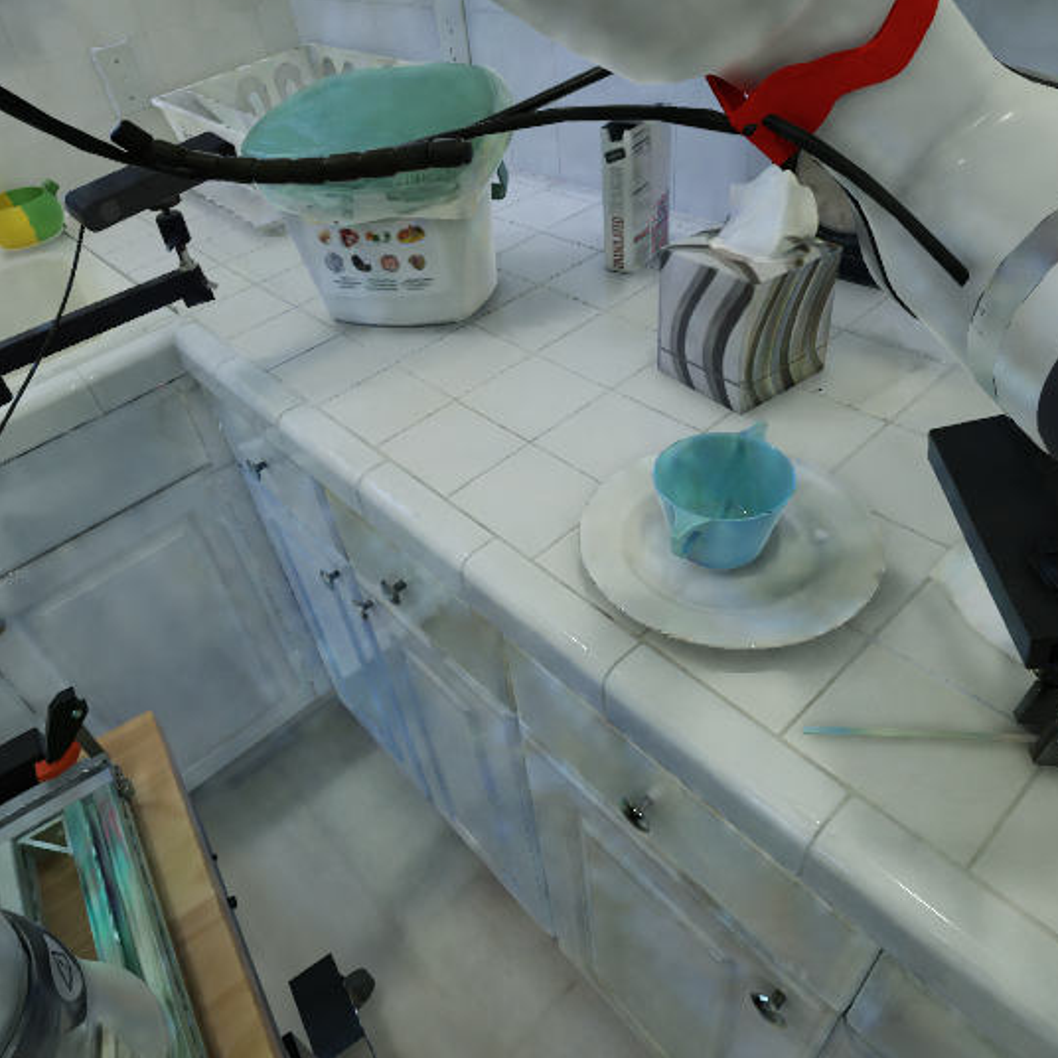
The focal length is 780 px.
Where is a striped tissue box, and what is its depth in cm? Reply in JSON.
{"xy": [753, 332], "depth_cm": 66.2}
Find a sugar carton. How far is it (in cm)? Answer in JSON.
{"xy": [648, 186], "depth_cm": 91.2}
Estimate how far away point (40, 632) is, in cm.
111.2
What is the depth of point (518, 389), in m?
0.803
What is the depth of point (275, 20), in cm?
154.3
